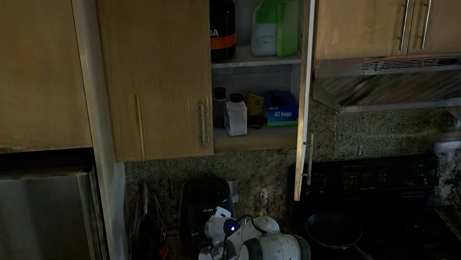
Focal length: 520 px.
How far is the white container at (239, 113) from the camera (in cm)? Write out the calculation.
True span: about 14.6 cm
Edge pixels: (236, 102), (236, 135)
Apparent span = 135 - 102 = 33 px
Depth = focal length * true span / apparent span = 520 * 14.6 / 33 = 230.1 cm
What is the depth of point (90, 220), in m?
1.710
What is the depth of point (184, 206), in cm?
239.6
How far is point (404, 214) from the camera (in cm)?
270.7
